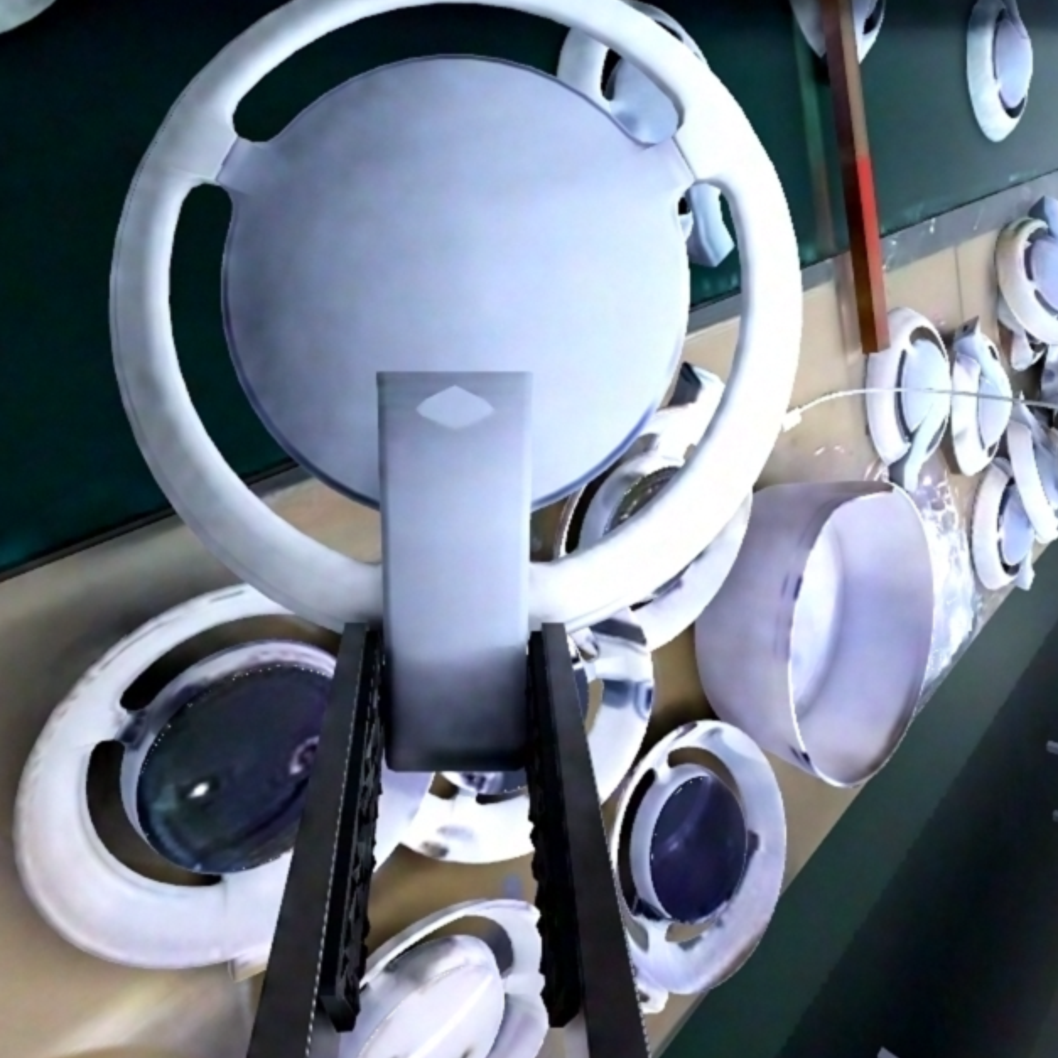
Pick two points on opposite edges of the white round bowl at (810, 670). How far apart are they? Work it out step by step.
Physical size ≈ 16.4 cm
Opposite edges: (766, 750), (890, 482)
Size in pixels = sqrt((890 - 766)^2 + (750 - 482)^2) = 295 px
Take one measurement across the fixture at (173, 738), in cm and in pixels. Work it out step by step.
Physical size ≈ 12.2 cm
Opposite edges: (122, 964), (207, 592)
Size in pixels = sqrt((207 - 122)^2 + (964 - 592)^2) = 382 px
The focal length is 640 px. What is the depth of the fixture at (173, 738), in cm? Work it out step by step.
Distance = focal length * physical size / size in pixels = 640 * 12.2 / 382 = 20.4 cm
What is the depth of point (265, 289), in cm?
10.5
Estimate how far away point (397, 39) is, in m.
0.28
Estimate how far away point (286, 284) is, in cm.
10.4
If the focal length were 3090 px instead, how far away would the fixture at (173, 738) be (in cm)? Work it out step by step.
Distance = focal length * physical size / size in pixels = 3090 * 12.2 / 382 = 98.7 cm
